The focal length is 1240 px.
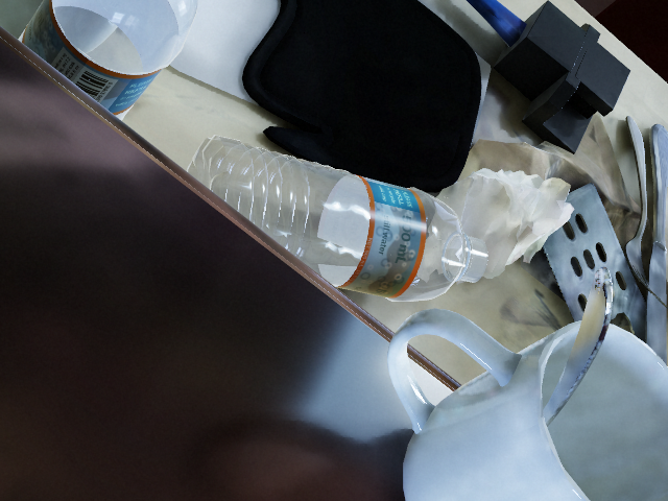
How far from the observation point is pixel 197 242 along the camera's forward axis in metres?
0.512

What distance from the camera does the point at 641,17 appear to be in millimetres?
2001

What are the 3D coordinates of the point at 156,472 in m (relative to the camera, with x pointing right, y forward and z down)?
(-0.066, 0.458, 0.082)

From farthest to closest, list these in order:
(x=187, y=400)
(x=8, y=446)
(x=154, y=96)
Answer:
(x=154, y=96) → (x=187, y=400) → (x=8, y=446)

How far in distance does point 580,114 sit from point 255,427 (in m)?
0.529

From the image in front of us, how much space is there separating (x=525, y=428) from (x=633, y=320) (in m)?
0.468

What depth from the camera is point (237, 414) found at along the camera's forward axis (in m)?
0.487

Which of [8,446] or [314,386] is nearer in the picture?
[8,446]

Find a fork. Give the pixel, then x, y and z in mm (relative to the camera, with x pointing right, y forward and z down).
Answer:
[633, 254], at (219, 911, 3)

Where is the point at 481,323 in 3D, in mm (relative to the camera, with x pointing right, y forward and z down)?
(96, 808, 47)

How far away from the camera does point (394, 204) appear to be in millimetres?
724

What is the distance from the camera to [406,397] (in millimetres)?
496

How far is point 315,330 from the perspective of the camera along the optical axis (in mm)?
526

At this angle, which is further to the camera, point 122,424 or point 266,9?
point 266,9

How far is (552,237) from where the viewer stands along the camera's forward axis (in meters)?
0.851

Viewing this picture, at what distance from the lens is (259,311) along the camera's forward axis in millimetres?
514

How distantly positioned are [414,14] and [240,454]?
48.9 cm

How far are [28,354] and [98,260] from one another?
0.167ft

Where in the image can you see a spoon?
[576,368]
